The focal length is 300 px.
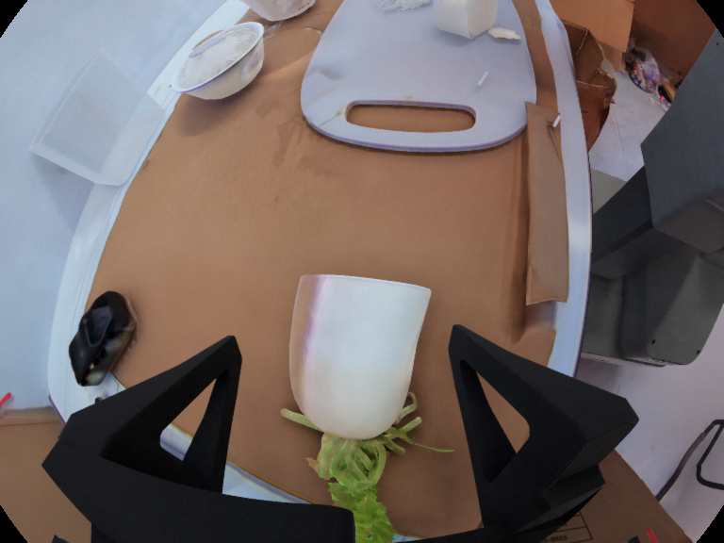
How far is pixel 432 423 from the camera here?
0.15 metres

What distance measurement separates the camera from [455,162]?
185 mm

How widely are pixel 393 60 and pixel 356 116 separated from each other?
0.233 ft

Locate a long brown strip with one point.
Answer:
[554, 240]

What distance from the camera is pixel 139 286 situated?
0.735ft

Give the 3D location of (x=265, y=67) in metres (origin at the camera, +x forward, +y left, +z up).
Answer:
(0.261, 0.106, 0.225)

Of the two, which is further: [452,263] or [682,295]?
[682,295]

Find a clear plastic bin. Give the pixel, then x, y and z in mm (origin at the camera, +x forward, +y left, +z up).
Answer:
(99,136), at (215, 294, 151)

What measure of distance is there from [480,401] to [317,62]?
0.977ft

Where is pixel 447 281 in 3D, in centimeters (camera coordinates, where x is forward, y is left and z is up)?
(16.8, -5.0, -0.6)

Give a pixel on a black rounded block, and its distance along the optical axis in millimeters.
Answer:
(107, 324), 187 millimeters

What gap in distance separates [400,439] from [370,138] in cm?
19.7

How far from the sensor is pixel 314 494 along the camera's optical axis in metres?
0.15

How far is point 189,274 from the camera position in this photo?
211 millimetres

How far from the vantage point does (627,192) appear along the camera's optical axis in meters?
0.38

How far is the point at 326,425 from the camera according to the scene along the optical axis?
11.6cm

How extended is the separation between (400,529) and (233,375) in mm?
142

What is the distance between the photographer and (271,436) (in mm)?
163

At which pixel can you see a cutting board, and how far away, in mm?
(419,63), 209 mm

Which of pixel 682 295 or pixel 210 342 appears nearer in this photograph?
pixel 210 342

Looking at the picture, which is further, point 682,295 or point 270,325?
point 682,295
